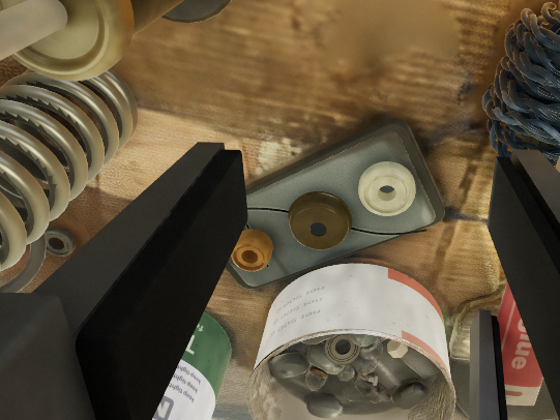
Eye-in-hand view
Estimate how far from the lens pixel [129, 39] is. Answer in metres. Number only.

0.175

How much is the distance from pixel [352, 228] to pixel [129, 39], in metres? Number only.

0.222

Seen from the camera, which is farther off, pixel [200, 183] or pixel [352, 228]?

pixel [352, 228]

Guess how far pixel [302, 400] is from the lens. Answer in metres. Number only.

0.443

How far does the camera sit from pixel [48, 237], in metres? Number only.

0.424

